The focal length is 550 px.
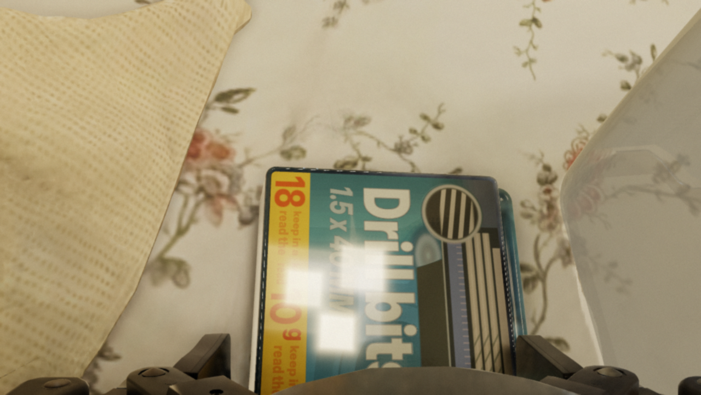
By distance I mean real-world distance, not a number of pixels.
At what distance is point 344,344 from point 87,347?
0.277 feet

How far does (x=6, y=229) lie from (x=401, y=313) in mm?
120

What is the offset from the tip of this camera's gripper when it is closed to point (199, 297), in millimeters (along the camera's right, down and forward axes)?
(-60, -17, 17)

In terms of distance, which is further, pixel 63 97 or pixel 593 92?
pixel 593 92

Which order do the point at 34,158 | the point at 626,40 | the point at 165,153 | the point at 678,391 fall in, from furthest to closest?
1. the point at 626,40
2. the point at 165,153
3. the point at 34,158
4. the point at 678,391

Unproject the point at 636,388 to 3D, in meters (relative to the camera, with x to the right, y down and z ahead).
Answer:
(0.060, 0.040, 0.115)

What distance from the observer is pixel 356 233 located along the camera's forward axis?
0.583ft

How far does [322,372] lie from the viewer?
161mm

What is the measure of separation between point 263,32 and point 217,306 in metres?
0.117

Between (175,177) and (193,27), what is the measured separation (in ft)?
0.205

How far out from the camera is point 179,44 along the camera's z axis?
216 mm

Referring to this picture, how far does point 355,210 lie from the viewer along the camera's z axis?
180mm

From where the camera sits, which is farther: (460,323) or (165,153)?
(165,153)

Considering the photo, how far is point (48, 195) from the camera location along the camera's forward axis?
168 mm

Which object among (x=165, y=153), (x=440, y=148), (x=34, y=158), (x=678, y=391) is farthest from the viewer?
(x=440, y=148)

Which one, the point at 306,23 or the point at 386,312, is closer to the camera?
the point at 386,312

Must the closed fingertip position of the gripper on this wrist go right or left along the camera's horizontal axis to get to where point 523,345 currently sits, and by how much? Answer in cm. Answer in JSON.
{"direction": "right", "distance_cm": 4.3}

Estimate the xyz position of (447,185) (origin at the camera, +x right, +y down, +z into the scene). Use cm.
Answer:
(3.3, -0.4, 18.9)

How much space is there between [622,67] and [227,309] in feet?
0.666

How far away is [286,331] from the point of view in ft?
0.538

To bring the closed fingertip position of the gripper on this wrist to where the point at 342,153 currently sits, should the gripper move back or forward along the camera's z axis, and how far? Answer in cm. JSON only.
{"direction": "forward", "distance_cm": 4.0}

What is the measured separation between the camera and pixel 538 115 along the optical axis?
0.240 metres

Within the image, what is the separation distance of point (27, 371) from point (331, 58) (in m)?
0.154

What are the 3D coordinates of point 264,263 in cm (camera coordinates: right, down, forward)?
(-2.7, 2.0, 16.9)

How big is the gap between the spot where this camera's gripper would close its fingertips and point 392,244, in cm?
3.7

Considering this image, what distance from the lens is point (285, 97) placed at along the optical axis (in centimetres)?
22.2

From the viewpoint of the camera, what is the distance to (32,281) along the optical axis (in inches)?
6.56
